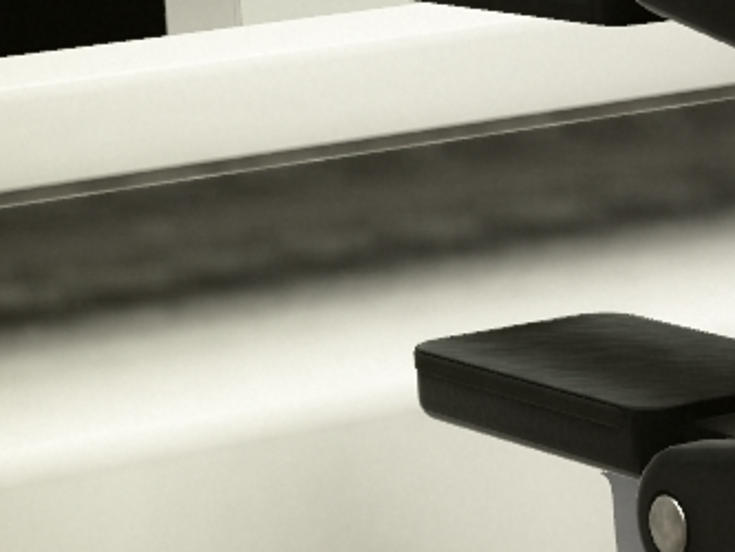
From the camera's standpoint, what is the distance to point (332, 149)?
0.395 metres

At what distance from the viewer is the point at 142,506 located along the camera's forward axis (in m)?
0.390

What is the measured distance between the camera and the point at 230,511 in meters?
0.394

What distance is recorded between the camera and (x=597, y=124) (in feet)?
1.400

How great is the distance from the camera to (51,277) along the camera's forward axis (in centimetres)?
39.9

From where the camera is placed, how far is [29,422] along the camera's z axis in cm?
38.8

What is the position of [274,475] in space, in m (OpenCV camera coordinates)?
(-0.009, 0.019, 0.396)

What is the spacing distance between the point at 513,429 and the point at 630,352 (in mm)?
13

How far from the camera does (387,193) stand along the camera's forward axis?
1.368ft

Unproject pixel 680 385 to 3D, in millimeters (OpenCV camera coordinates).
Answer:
(25, 9, 330)

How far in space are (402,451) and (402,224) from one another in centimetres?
2.7

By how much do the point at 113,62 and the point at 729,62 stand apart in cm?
6.8

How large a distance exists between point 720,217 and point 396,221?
0.039 m

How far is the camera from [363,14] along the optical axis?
1.352ft

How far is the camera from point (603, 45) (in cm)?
40.9

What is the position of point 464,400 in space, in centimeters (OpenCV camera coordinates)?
(0.8, 1.1, 34.5)

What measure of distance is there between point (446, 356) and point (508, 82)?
63 millimetres
